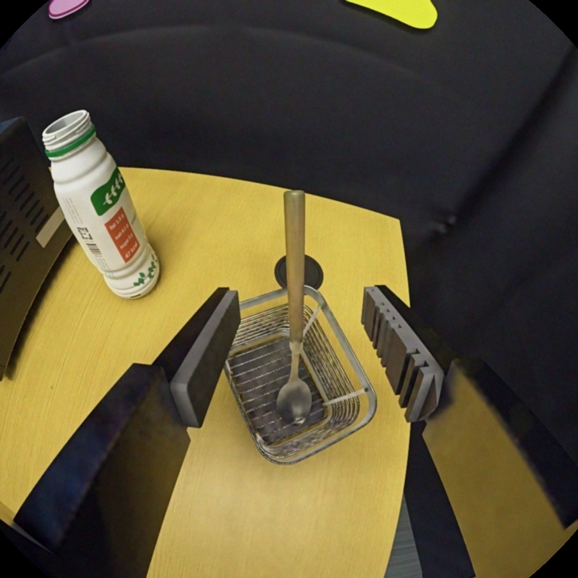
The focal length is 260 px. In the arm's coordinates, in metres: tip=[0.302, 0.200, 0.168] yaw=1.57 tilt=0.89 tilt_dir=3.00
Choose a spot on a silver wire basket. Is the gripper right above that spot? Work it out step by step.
Silver wire basket: pixel (265, 379)
Where the gripper would land: (266, 386)
Offset right in the image ≈ -0.001 m
Offset up in the image ≈ 0.007 m
Image right, in the arm's axes = (cos(yaw), sin(yaw)) = (cos(1.57), sin(1.57)) = (0.001, 1.000)
Image up, in the arm's axes = (-sin(yaw), cos(yaw)) = (-1.000, 0.001)
Move = offset right × image right + offset up × image up = -0.001 × (0.001, 1.000) + 0.007 × (-1.000, 0.001) = (-0.007, -0.001) m
Goal = tip + move = (0.302, 0.200) + (-0.007, -0.001) = (0.295, 0.199) m
Distance to move = √((-0.007)² + (-0.001)²) = 0.007 m
Lined up (within 0.02 m)? 0.007 < 0.02, so yes
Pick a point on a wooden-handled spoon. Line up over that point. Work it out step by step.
Wooden-handled spoon: pixel (299, 403)
Where the gripper would land: (266, 386)
Offset right in the image ≈ 0.029 m
Offset up in the image ≈ -0.016 m
Image right, in the arm's axes = (cos(yaw), sin(yaw)) = (cos(1.57), sin(1.57)) = (0.001, 1.000)
Image up, in the arm's axes = (-sin(yaw), cos(yaw)) = (-1.000, 0.001)
Move = offset right × image right + offset up × image up = 0.029 × (0.001, 1.000) + (-0.016) × (-1.000, 0.001) = (0.016, 0.029) m
Goal = tip + move = (0.302, 0.200) + (0.016, 0.029) = (0.318, 0.229) m
Distance to move = √(0.016² + 0.029²) = 0.033 m
Lined up before moving (within 0.02 m)? 0.033 ≥ 0.02, so no
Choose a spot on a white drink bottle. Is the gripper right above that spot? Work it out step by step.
White drink bottle: pixel (105, 213)
Where the gripper would land: (266, 386)
Offset right in the image ≈ -0.134 m
Offset up in the image ≈ 0.091 m
Image right, in the arm's axes = (cos(yaw), sin(yaw)) = (cos(1.57), sin(1.57)) = (0.001, 1.000)
Image up, in the arm's axes = (-sin(yaw), cos(yaw)) = (-1.000, 0.001)
Move = offset right × image right + offset up × image up = -0.134 × (0.001, 1.000) + 0.091 × (-1.000, 0.001) = (-0.091, -0.134) m
Goal = tip + move = (0.302, 0.200) + (-0.091, -0.134) = (0.211, 0.066) m
Distance to move = √((-0.091)² + (-0.134)²) = 0.162 m
Lined up (within 0.02 m)? 0.162 ≥ 0.02, so no
